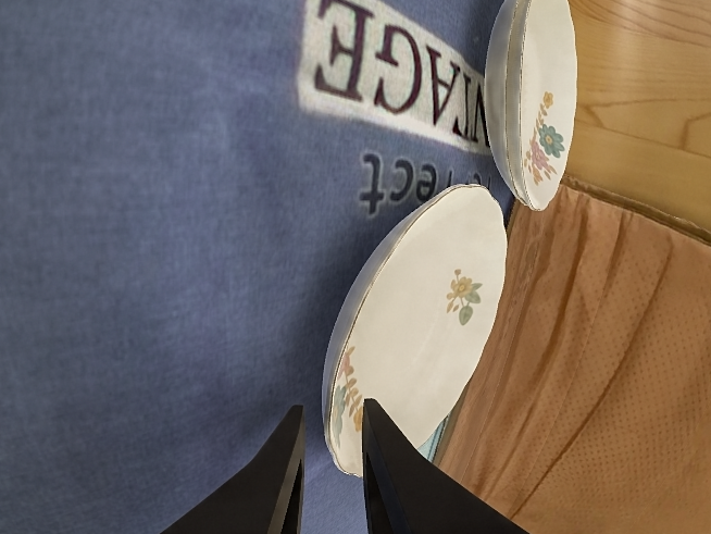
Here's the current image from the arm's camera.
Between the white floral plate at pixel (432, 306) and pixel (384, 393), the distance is 41 mm.
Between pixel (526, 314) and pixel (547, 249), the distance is 50 mm.
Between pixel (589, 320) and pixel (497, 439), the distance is 130 mm.
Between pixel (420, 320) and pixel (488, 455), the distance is 237 mm.
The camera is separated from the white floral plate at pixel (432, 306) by 166 mm.
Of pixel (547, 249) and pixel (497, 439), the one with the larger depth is pixel (497, 439).
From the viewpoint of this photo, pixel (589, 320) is 272 mm away.
